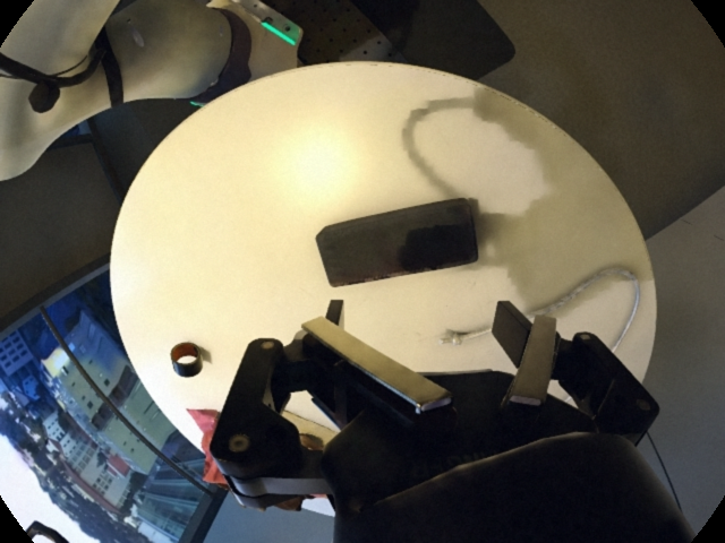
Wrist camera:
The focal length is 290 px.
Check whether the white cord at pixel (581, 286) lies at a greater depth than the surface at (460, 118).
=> yes
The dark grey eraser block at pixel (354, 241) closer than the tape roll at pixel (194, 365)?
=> yes
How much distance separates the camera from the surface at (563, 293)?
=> approximately 242mm
